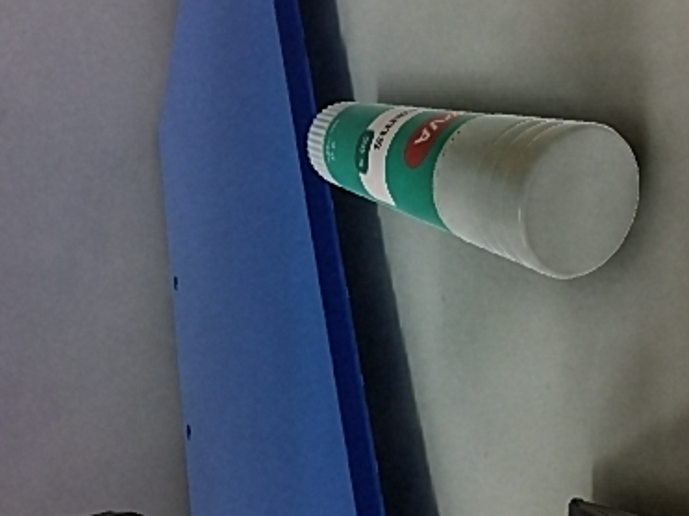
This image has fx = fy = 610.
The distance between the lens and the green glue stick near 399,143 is 10.1 cm.
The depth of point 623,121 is 8.1 cm.
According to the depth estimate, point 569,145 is 7.1 cm from the camera.
